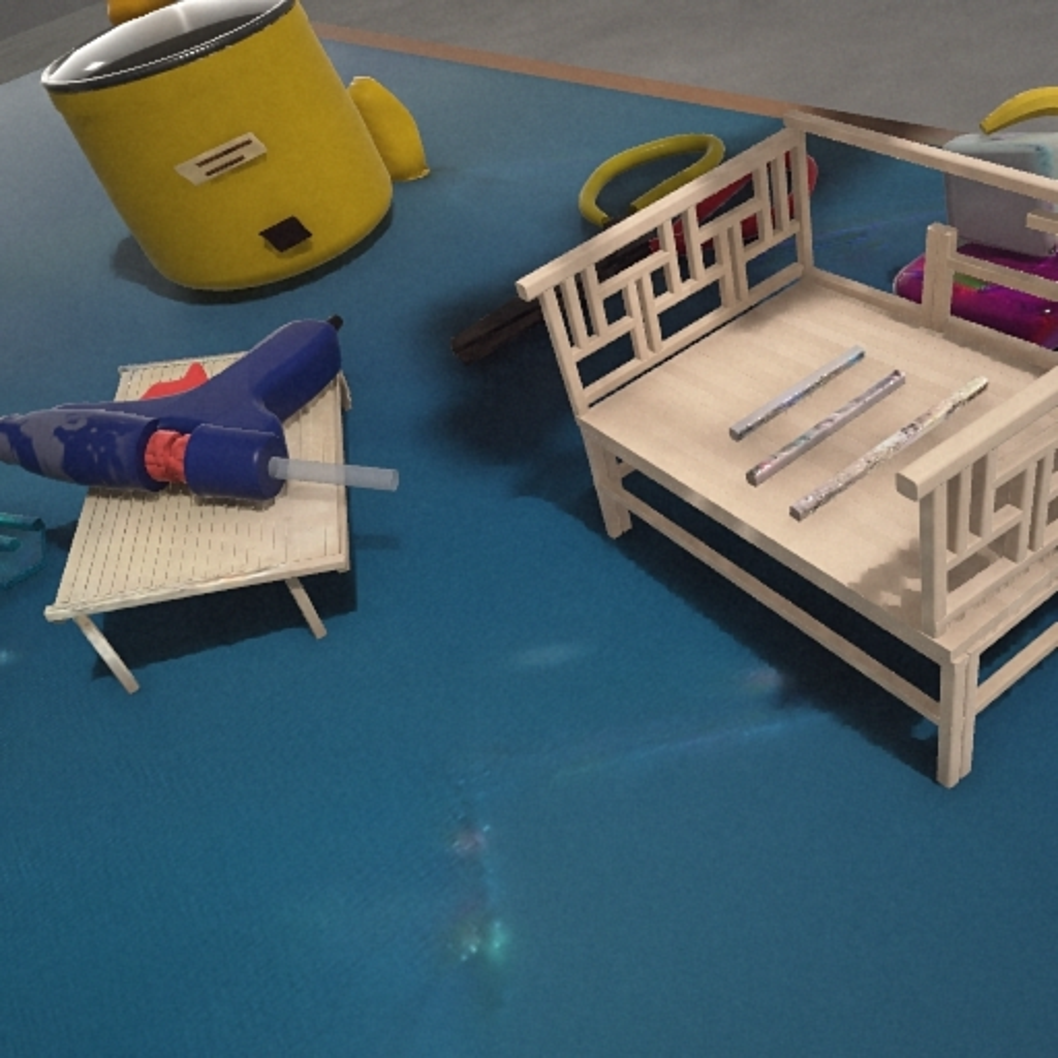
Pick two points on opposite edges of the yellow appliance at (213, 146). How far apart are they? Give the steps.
True span ~ 13.8 cm
Endpoints: (114, 206), (336, 74)
Span in the image = sqrt((336 - 114)**2 + (206 - 74)**2) = 258 px
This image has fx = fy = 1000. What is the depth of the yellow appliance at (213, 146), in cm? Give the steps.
Distance from the camera = focal length * true span / span in the image = 1000 * 13.8 / 258 = 53.5 cm
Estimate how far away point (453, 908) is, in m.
0.25
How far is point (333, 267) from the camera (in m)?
0.56
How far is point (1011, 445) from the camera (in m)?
0.25
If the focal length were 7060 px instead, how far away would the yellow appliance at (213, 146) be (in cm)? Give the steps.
Distance from the camera = focal length * true span / span in the image = 7060 * 13.8 / 258 = 377.6 cm
